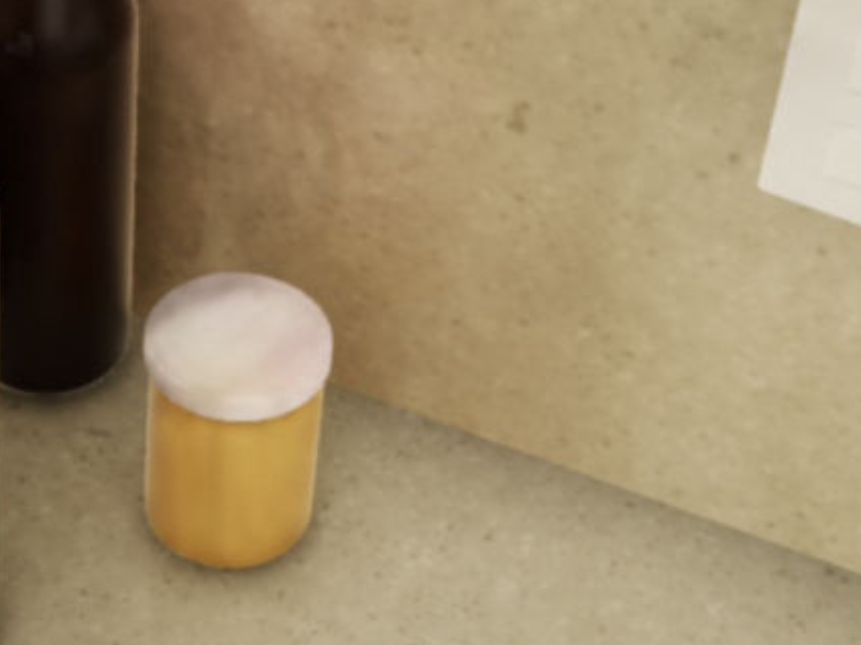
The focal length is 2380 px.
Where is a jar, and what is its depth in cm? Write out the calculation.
Position in the image: (228, 418)
Edge pixels: (238, 273), (238, 567)
Size in pixels = 567 - 273 = 294 px
True size: about 11.4 cm
Depth = focal length * true size / size in pixels = 2380 * 11.4 / 294 = 92.3 cm
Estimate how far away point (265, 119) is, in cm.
92.8
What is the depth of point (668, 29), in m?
0.83
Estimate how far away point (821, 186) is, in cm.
83.7
